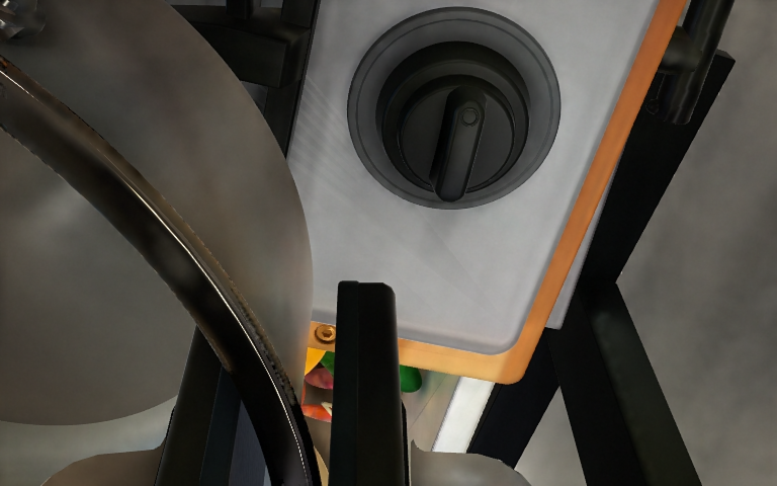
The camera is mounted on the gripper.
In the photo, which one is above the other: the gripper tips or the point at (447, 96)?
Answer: The point at (447, 96).
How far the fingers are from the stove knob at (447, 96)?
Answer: 8.2 cm.
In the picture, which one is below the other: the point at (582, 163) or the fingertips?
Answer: The fingertips.
